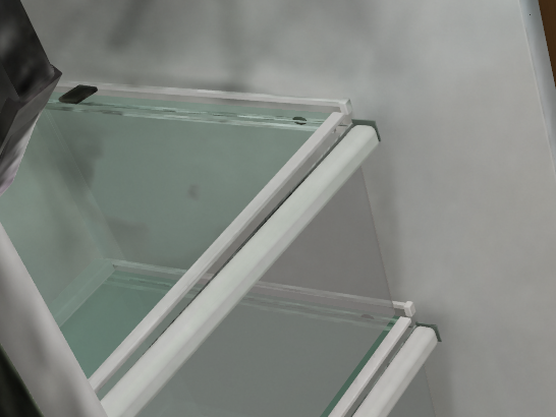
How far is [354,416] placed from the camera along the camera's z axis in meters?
1.079

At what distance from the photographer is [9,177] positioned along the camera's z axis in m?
0.429

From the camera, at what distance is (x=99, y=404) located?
1.679 ft

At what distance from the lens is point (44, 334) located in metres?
0.484

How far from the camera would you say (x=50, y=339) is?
1.597ft

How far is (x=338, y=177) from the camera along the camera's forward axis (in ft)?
3.243

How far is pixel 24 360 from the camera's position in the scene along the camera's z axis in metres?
0.478
